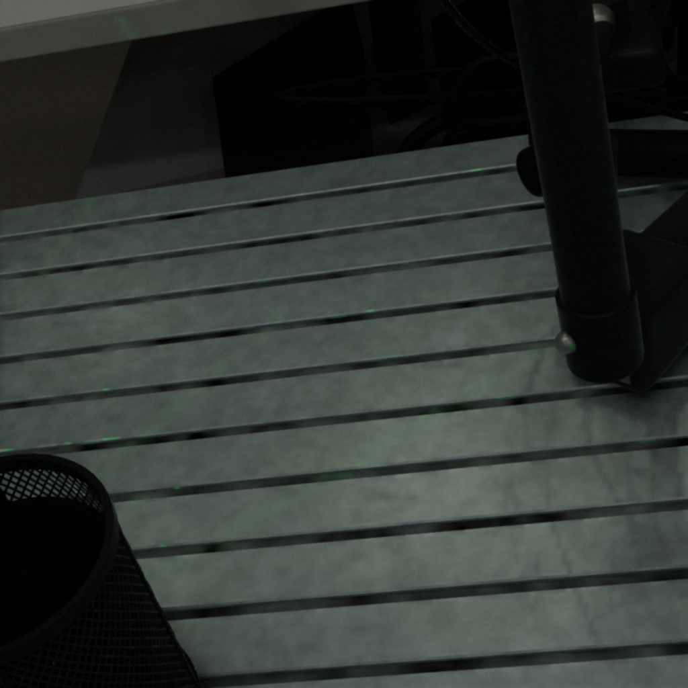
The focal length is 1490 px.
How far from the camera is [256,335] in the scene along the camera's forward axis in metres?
0.66

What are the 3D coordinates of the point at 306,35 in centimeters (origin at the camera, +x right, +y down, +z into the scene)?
(-2.2, -17.9, 86.8)

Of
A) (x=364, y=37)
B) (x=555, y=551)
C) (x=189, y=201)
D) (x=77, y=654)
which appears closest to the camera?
(x=77, y=654)

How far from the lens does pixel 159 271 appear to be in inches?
28.09

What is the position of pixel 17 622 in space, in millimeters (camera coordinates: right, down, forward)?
(-116, 99, 530)

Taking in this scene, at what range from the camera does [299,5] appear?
749 mm

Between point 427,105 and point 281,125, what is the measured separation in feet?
0.32

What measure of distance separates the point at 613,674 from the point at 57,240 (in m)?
0.38

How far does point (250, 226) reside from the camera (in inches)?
28.48

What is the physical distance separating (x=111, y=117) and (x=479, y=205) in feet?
1.05

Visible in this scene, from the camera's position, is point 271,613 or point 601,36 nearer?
point 271,613

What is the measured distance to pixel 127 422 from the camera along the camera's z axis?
64.0 cm

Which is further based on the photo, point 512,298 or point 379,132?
point 379,132

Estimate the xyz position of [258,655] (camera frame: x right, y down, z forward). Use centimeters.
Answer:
(-3.1, 11.1, 53.3)

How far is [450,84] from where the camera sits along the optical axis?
0.80 meters

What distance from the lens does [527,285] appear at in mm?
646

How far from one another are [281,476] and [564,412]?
115mm

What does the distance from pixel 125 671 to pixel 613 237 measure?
0.20 metres

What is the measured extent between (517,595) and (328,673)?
0.07 metres

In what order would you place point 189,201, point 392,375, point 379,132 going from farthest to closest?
1. point 379,132
2. point 189,201
3. point 392,375

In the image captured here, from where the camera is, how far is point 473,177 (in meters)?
0.72

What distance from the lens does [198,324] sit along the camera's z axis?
67.8cm

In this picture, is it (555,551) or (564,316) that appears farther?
(555,551)
